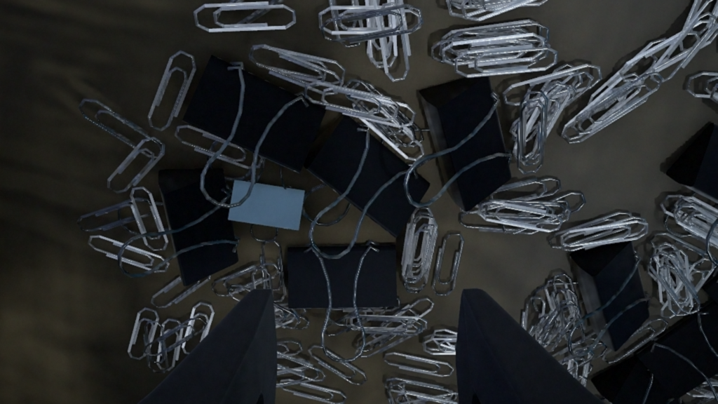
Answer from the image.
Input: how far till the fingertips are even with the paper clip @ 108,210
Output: 3.6 inches.
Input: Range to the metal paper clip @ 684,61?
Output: 6.8 inches.
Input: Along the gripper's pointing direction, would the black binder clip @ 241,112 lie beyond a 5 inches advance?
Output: No.
